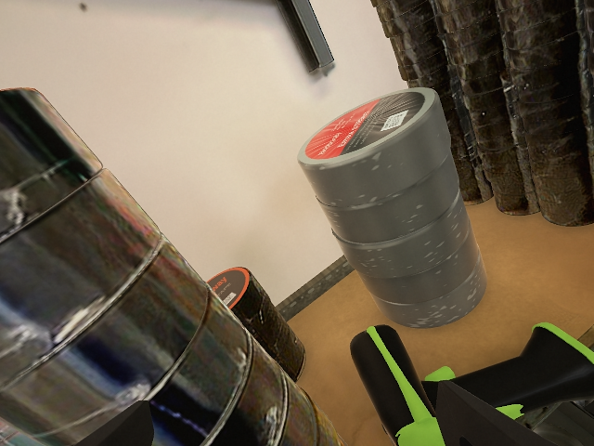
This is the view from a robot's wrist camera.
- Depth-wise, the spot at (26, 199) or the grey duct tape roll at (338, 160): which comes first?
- the spot at (26, 199)
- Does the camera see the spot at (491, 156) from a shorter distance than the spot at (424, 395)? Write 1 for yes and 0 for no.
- 0
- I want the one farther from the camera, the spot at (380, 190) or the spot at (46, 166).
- the spot at (380, 190)
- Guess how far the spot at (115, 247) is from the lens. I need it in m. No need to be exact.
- around 0.16 m
